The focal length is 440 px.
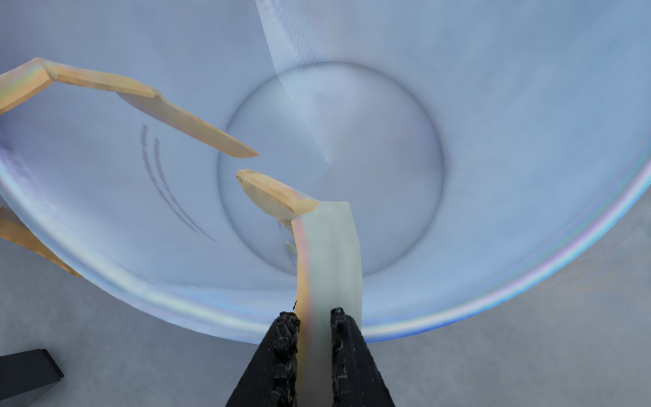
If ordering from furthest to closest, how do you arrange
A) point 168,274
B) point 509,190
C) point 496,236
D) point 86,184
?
point 509,190 > point 496,236 > point 86,184 > point 168,274

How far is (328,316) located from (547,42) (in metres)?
0.261

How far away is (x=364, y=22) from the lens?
0.453 meters

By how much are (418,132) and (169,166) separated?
0.950 ft

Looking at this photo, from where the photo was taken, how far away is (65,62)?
0.227m

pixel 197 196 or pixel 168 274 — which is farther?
pixel 197 196

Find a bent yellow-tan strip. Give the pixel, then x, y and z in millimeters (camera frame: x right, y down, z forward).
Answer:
[17, 88], at (-104, -39, 148)

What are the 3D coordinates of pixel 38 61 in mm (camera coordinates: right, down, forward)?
(-100, -49, 152)

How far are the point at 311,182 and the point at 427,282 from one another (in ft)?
1.004

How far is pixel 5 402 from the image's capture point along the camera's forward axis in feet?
1.284

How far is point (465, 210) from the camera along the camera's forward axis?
0.369m

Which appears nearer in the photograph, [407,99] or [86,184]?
[86,184]

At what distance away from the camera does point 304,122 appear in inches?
20.40

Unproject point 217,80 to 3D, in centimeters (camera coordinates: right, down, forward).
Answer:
(-11.1, -12.5, 44.7)

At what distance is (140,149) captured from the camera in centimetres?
30.1

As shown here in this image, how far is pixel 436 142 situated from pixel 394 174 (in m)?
0.063

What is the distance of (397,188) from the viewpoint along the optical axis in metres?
0.501

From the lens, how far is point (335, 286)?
9.9 centimetres
